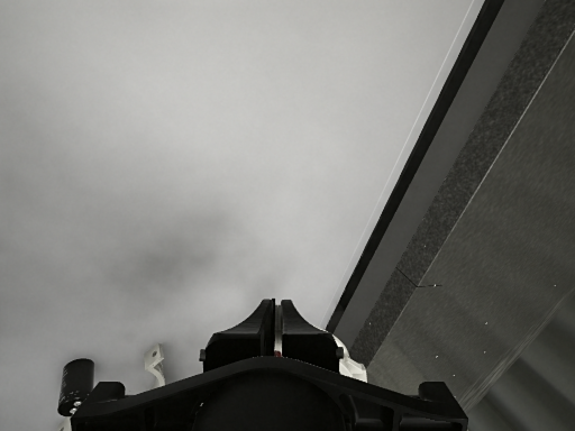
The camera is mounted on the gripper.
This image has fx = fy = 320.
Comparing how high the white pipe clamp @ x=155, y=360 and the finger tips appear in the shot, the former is lower.
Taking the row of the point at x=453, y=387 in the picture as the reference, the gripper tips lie above it.
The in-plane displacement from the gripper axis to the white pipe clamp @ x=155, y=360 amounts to 135 millimeters to the left and 119 millimeters down.
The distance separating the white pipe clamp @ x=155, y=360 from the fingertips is 215 millimeters.
